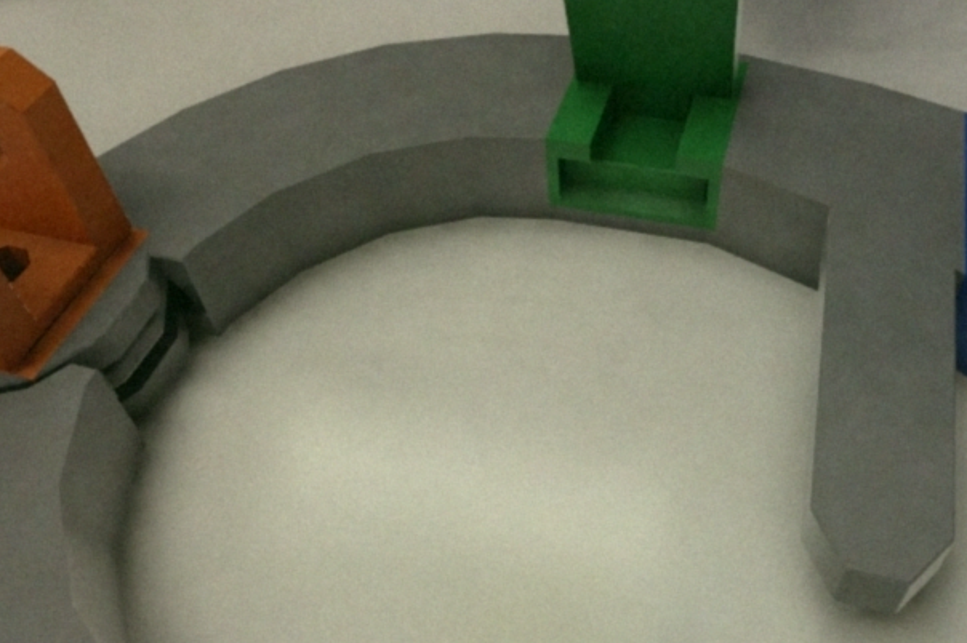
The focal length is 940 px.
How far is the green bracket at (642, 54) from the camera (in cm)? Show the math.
Actual size ≈ 2.4 cm
Endpoints: (571, 49), (737, 62)
Size in the image = √((737 − 571)² + (62 − 49)²) = 167 px
Distance from the camera = focal length × actual size ÷ size in the image = 940 × 2.4 ÷ 167 = 13.5 cm
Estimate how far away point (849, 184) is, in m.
0.127
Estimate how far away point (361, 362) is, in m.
0.131
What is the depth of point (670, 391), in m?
0.126
